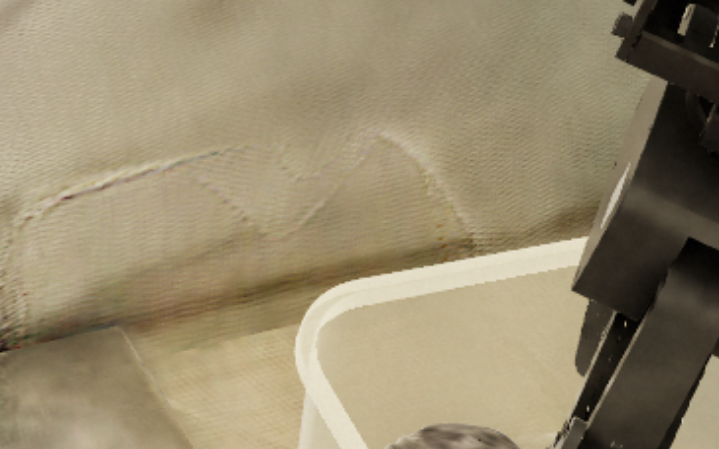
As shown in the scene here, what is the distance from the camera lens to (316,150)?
40.73 inches

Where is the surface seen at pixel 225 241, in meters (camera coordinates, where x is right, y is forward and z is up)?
(-0.038, 1.045, -0.005)

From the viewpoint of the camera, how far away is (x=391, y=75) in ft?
3.366

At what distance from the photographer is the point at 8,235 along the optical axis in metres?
0.990

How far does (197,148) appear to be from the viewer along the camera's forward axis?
39.57 inches

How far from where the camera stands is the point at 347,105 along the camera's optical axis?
1026mm

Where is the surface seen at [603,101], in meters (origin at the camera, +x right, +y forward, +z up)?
(0.073, 1.092, 0.037)

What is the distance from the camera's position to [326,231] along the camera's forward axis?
1068 mm

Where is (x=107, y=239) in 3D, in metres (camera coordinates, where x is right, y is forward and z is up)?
(-0.070, 1.015, -0.004)

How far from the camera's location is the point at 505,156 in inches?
42.80

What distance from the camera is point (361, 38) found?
1006 mm

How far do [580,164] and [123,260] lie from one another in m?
0.161

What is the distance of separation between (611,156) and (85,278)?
0.184m

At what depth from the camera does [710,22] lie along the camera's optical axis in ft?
3.014
